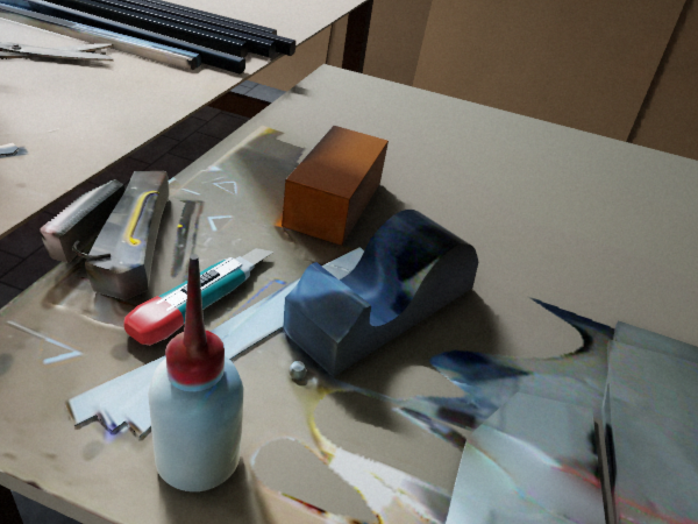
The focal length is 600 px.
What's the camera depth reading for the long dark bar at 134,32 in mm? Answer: 798
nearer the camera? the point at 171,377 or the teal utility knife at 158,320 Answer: point at 171,377
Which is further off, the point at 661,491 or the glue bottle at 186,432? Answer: point at 661,491
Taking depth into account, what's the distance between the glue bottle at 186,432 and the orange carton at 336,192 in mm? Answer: 289
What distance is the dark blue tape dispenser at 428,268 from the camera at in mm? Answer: 475
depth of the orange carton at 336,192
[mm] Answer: 557
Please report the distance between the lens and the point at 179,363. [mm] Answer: 312
